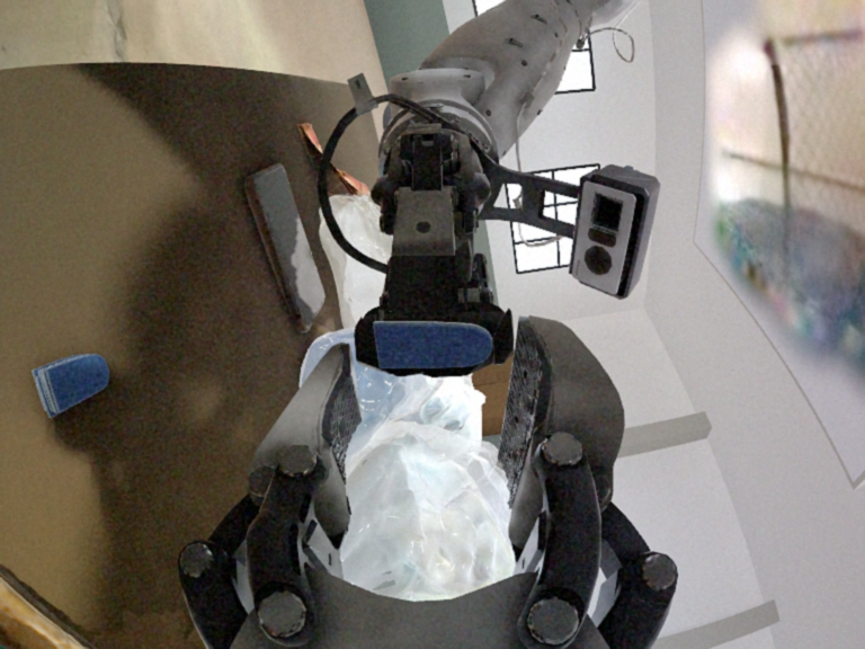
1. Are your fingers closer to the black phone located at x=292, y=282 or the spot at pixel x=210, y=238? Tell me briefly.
It would be the spot at pixel x=210, y=238.
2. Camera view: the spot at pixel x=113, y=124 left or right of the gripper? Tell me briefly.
The answer is left.
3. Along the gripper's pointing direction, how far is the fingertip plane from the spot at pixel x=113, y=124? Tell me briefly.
123 mm or so.
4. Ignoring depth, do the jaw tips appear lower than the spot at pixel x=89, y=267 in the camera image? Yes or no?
Yes.
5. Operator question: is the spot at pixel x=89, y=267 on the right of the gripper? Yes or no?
No
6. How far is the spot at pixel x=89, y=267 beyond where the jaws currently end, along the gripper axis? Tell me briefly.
Looks like 53 mm.
